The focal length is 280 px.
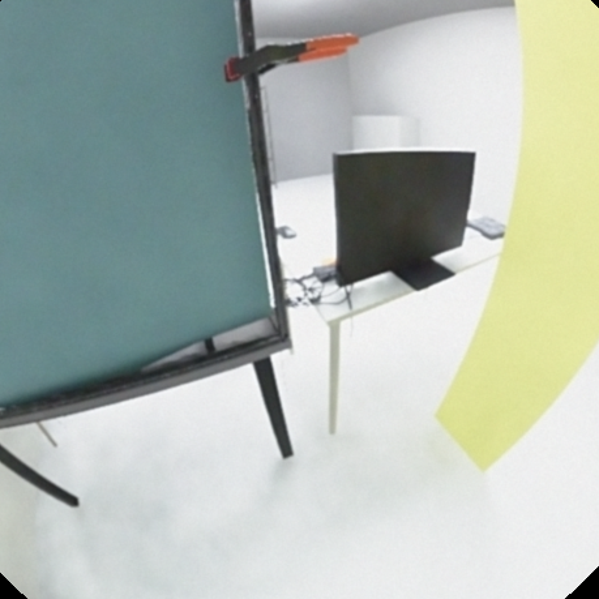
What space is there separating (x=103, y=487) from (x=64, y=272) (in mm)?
1187

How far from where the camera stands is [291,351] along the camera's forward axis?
5.099ft

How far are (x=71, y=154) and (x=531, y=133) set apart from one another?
36.37 inches

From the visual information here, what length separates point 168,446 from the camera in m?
1.121

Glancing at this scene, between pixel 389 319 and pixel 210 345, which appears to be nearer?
pixel 210 345

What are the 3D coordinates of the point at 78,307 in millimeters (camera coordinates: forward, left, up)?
(414, 407, -19)

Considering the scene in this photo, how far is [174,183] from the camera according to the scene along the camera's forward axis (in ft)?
1.269

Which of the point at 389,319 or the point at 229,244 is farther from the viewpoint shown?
the point at 389,319

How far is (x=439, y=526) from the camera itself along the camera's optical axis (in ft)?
2.451

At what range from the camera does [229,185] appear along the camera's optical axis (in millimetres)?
429

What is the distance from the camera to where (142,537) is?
74.6 centimetres

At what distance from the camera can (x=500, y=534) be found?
0.636m

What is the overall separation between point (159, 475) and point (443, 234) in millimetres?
1496

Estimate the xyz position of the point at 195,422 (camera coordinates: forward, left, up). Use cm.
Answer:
(124.0, 50.8, -60.6)

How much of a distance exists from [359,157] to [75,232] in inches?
23.46

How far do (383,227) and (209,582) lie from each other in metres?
1.350

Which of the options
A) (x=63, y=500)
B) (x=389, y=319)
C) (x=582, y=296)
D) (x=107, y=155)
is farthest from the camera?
(x=389, y=319)

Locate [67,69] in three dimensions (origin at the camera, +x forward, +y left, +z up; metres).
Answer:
(0.209, 0.337, 0.327)

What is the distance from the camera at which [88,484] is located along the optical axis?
0.891 metres

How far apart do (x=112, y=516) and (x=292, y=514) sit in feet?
2.629

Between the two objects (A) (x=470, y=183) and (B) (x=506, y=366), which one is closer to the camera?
(B) (x=506, y=366)

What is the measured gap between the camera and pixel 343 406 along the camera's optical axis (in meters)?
1.277

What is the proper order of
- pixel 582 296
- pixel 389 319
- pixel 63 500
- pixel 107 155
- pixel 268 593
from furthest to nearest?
pixel 389 319
pixel 63 500
pixel 268 593
pixel 582 296
pixel 107 155
